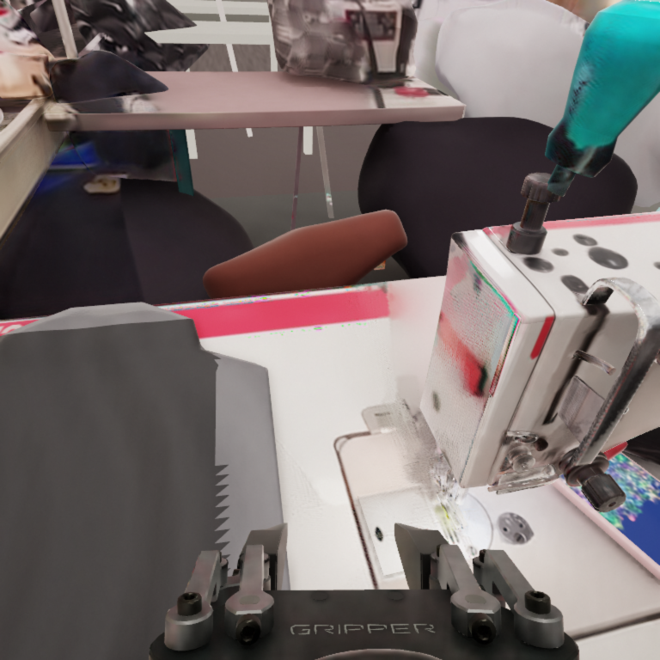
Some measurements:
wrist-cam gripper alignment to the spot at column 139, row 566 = 13.0 centimetres left, then 5.9 centimetres down
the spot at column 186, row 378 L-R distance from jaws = 13.9 centimetres left
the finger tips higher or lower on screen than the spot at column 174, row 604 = Higher
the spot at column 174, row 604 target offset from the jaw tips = 10.1 centimetres left, then 7.5 centimetres down, then 8.8 centimetres forward
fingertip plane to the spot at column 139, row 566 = 10.7 centimetres
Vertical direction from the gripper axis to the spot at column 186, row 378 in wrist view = Up
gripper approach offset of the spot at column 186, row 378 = 23.9 centimetres
